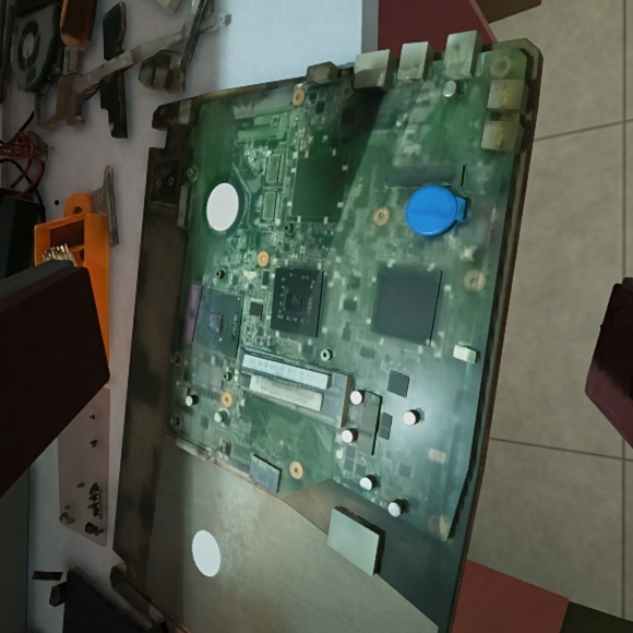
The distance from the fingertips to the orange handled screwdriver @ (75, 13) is 448 millimetres.
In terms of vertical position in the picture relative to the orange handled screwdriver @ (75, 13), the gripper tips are further down.
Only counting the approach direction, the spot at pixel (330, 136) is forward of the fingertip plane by 176 millimetres.
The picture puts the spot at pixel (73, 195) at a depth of 393 millimetres.
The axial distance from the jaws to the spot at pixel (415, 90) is 156 millimetres.
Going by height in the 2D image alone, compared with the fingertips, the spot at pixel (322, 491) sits lower.
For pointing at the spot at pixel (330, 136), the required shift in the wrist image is up.
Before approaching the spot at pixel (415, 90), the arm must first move 30 millimetres right and 46 millimetres up.
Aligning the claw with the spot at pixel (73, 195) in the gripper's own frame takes 241 millimetres left and 27 millimetres down.
